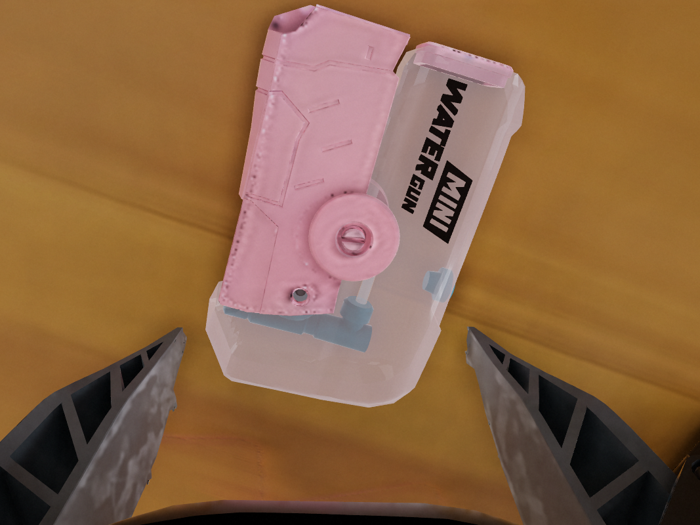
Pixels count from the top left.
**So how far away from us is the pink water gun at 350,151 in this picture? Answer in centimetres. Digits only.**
12.0

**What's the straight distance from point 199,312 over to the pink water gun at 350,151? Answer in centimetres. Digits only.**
7.2

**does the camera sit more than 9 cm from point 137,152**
yes

